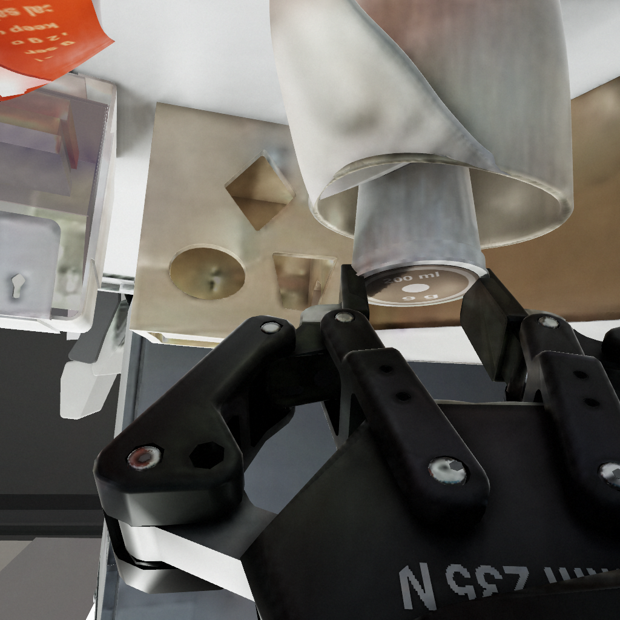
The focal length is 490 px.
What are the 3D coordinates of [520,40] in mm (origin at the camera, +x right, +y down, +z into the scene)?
(56, -71, 129)

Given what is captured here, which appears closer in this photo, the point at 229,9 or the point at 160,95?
the point at 229,9

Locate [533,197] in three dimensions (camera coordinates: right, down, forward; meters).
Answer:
(0.078, -0.039, 0.170)

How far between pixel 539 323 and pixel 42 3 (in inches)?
6.15

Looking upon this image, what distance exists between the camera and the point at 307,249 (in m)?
0.309

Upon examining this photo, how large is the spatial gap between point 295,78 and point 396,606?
0.374 feet

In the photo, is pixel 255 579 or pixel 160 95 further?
pixel 160 95

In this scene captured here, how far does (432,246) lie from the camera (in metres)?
0.144

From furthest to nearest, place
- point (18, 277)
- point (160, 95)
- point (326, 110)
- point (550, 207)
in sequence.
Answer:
1. point (18, 277)
2. point (160, 95)
3. point (550, 207)
4. point (326, 110)

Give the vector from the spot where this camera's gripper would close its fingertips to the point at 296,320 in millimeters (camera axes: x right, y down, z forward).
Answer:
(-44, 13, 133)

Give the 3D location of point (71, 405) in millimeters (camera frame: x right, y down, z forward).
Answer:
(-719, 288, 1466)

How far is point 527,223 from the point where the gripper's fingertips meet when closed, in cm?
4.8

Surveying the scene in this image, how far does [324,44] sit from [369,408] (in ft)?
0.273

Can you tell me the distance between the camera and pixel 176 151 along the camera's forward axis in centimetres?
29.8

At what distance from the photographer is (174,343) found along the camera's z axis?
41.3 centimetres

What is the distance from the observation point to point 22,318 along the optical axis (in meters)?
0.255

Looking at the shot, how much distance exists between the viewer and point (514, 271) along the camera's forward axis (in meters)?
0.280

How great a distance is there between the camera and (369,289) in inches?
6.45

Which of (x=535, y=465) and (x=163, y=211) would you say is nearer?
(x=535, y=465)

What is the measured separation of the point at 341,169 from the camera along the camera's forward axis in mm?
137

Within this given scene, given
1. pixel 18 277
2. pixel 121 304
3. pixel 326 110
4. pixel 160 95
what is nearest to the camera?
pixel 326 110

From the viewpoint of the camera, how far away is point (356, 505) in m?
0.074

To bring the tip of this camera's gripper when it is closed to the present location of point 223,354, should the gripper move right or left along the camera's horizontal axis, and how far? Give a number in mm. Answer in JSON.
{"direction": "left", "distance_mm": 54}

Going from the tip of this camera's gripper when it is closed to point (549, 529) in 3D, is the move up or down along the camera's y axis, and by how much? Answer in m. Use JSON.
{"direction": "down", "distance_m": 0.039}

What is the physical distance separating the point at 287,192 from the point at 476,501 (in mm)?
376

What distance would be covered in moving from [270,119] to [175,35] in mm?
85
